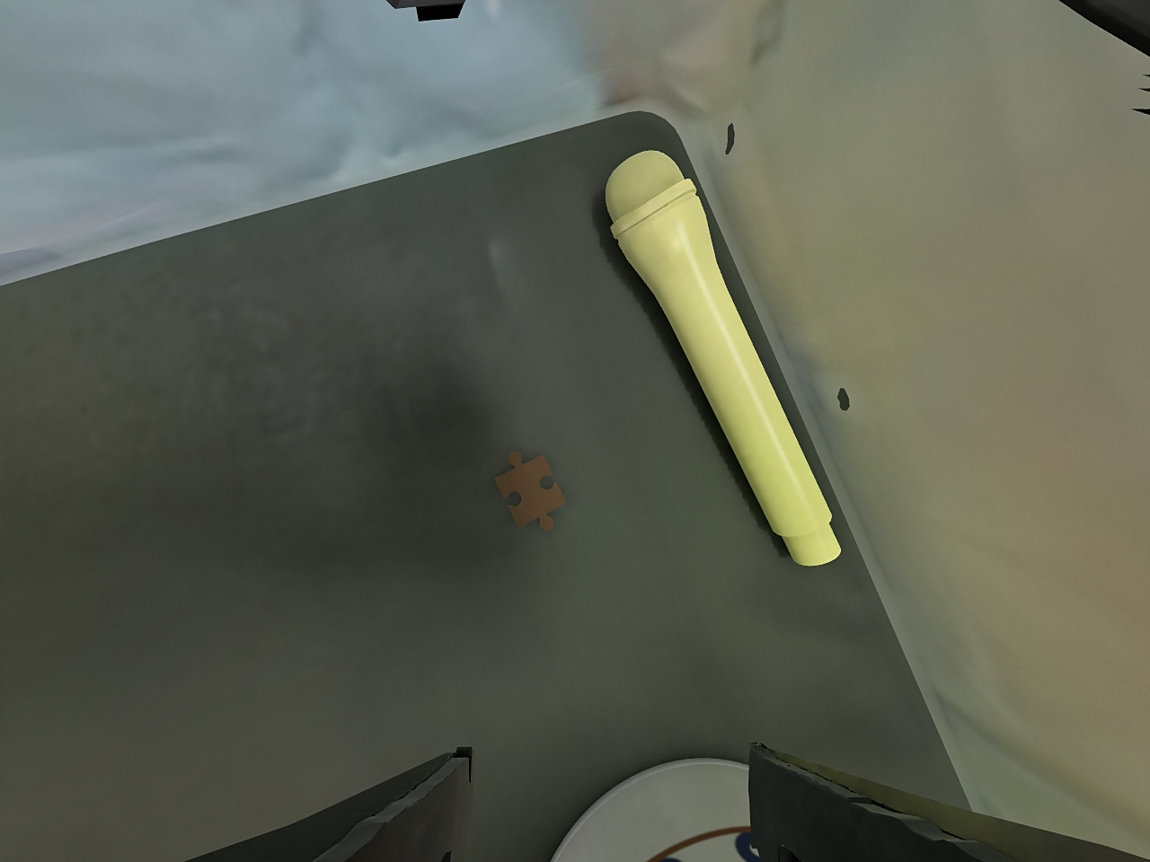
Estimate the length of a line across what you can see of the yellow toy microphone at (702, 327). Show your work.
True size ≈ 23.8 cm
Edge pixels: (631, 157), (801, 564)
Apparent size = √((801 − 631)² + (564 − 157)²) = 441 px
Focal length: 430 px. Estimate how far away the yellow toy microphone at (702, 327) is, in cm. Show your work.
Depth = focal length × true size / apparent size = 430 × 23.8 / 441 = 23.2 cm
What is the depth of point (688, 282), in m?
0.224
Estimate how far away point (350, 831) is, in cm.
3.8
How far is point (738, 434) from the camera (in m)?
0.232
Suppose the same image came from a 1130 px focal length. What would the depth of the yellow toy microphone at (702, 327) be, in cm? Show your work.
Depth = focal length × true size / apparent size = 1130 × 23.8 / 441 = 61.0 cm
